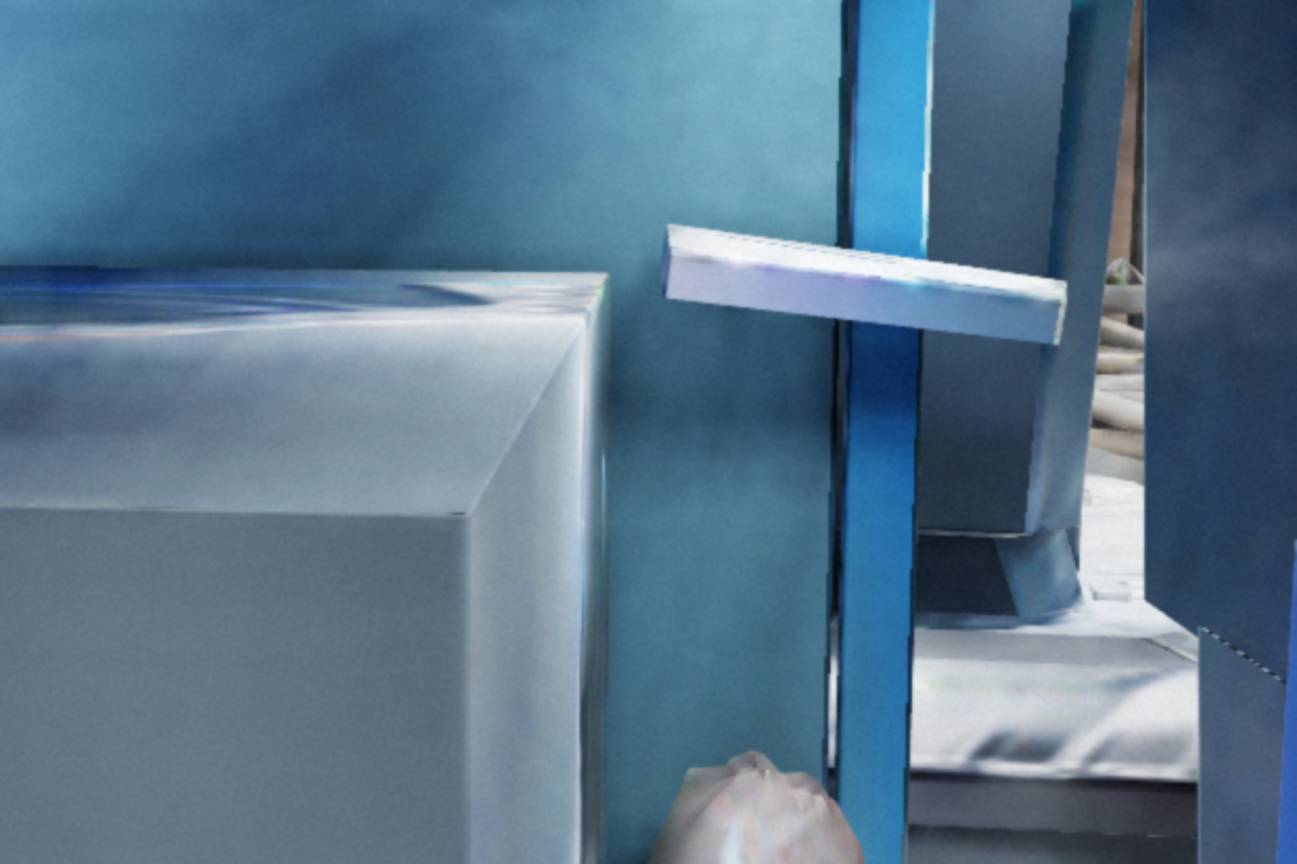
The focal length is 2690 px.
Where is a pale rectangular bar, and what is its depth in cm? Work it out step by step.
Location: (919, 298)
Endpoints: (661, 259), (1064, 317)
Size in pixels = √((1064 − 661)² + (317 − 259)²) = 407 px
Actual size ≈ 13.0 cm
Distance = focal length × actual size ÷ size in pixels = 2690 × 13.0 ÷ 407 = 85.9 cm
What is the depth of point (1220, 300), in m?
0.747
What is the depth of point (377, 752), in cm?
52.4
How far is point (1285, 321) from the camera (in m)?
0.702
